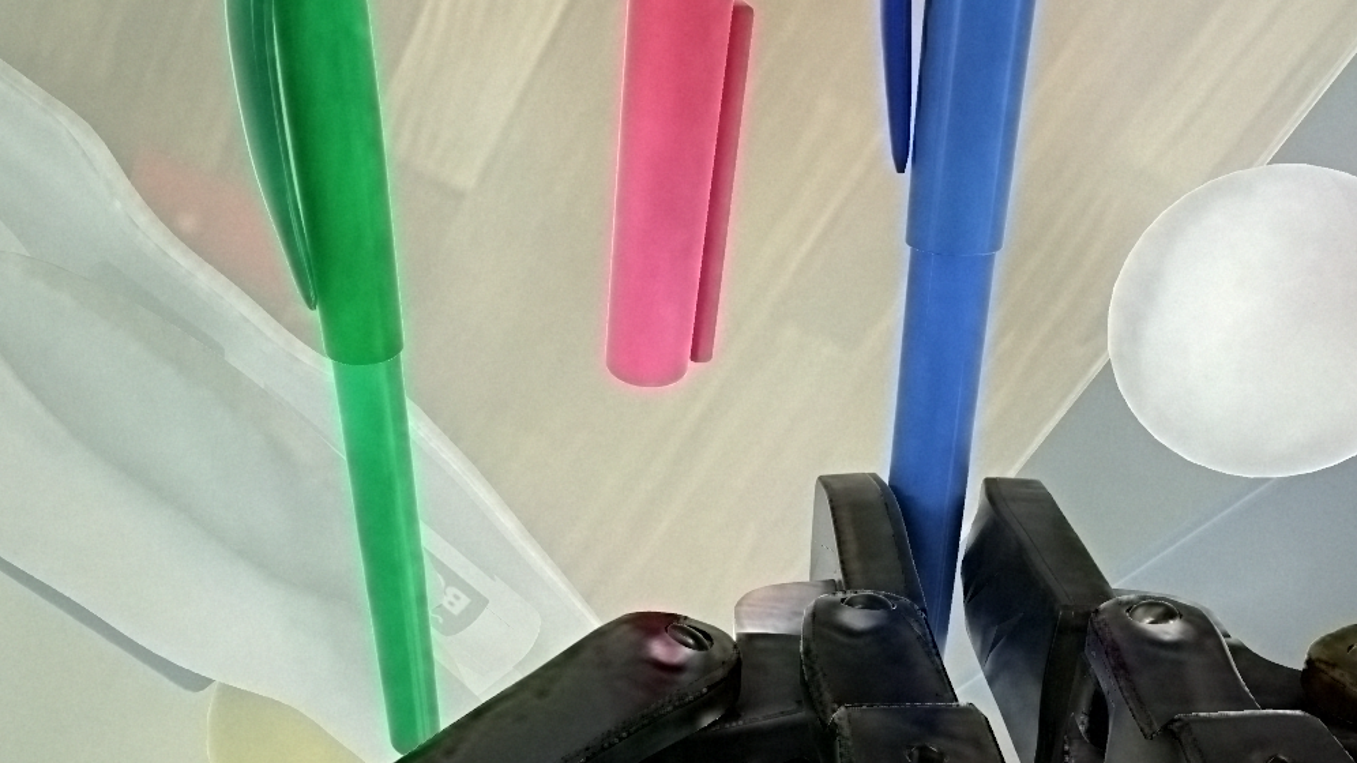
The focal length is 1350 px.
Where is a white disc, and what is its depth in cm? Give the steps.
Location: (1232, 278)
Endpoints: (1277, 163), (1277, 476)
Size in the image = 476 - 163 = 313 px
True size ≈ 4.0 cm
Depth = focal length * true size / size in the image = 1350 * 4.0 / 313 = 17.3 cm
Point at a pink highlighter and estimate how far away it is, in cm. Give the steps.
Location: (666, 176)
Endpoints: (625, 32), (752, 40)
Size in the image = sqrt((752 - 625)^2 + (40 - 32)^2) = 127 px
True size ≈ 1.5 cm
Depth = focal length * true size / size in the image = 1350 * 1.5 / 127 = 15.9 cm
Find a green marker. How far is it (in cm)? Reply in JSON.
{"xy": [403, 654], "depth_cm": 21.1}
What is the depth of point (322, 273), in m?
0.172
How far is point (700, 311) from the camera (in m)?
0.184
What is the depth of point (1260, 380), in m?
0.166
